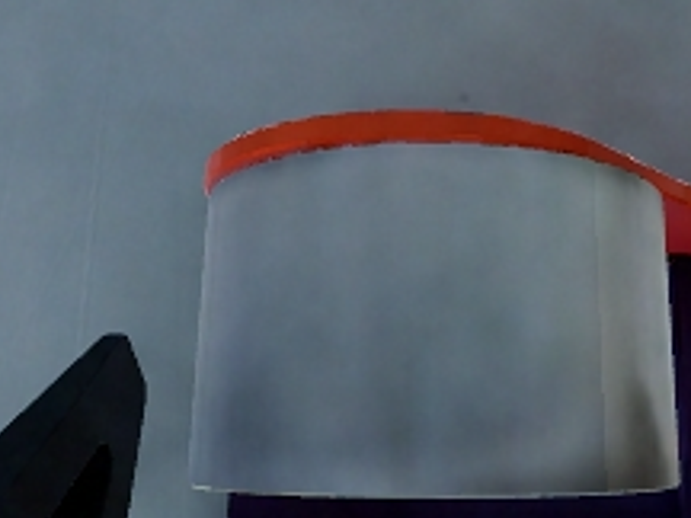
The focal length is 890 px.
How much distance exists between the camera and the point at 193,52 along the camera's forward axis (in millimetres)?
232

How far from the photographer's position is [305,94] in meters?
0.228

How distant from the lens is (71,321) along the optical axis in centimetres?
22.0

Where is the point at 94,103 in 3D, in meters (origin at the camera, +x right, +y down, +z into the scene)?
(-0.062, -0.040, 0.230)

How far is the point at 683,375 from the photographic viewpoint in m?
0.201

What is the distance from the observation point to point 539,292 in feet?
0.412

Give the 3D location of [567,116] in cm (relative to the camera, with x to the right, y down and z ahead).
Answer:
(5.9, -3.7, 22.4)

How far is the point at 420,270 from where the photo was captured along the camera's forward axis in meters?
0.125

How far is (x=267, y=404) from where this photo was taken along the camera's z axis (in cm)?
13.2

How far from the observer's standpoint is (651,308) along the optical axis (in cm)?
13.8

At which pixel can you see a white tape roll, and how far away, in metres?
(407, 391), 0.123 metres
